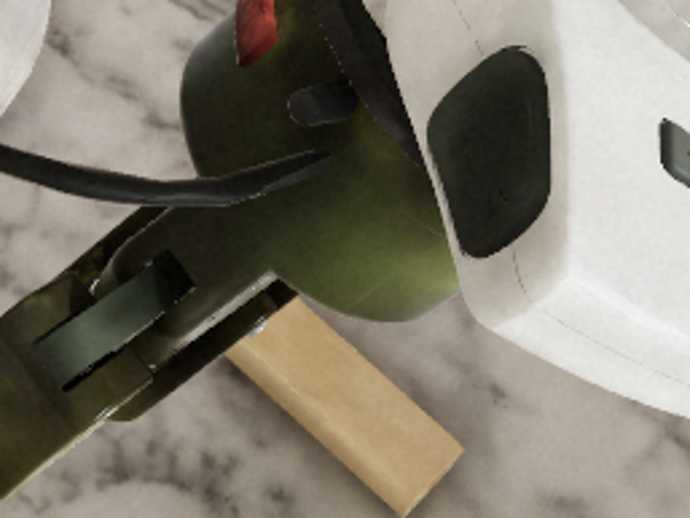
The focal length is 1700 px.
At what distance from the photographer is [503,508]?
0.526 m

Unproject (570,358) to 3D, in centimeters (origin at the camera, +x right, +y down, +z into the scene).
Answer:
(3.4, 1.5, 26.1)

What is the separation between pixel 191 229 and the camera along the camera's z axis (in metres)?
0.329

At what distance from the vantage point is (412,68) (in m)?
0.281

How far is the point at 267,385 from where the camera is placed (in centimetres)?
52.3

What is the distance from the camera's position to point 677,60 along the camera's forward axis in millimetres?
275

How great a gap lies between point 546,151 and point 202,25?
0.349 meters

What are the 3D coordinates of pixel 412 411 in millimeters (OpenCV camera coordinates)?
(20, 46, 518)

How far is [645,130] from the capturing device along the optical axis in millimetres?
267

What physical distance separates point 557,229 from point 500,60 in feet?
0.104

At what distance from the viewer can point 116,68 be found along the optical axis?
1.882ft

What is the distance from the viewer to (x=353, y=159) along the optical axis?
1.011 ft

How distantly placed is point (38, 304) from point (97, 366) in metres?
0.019
